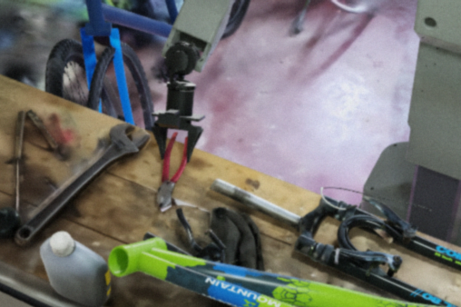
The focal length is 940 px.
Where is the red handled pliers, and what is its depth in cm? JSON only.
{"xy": [162, 203], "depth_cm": 194.5}
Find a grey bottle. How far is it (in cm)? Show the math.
Position in the image: (85, 276)
Endpoints: (40, 250), (109, 292)
Span in the image = √((109 - 40)² + (292 - 250)²) = 81 px
True span ≈ 15.8 cm
Distance from the camera = focal length × true span / span in the image = 940 × 15.8 / 81 = 183.4 cm
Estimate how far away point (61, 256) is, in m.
1.680
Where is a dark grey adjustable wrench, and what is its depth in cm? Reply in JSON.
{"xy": [126, 149], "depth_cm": 204.2}
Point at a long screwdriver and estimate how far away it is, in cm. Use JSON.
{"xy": [18, 134], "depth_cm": 209.0}
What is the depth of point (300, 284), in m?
1.675
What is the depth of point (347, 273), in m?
1.808
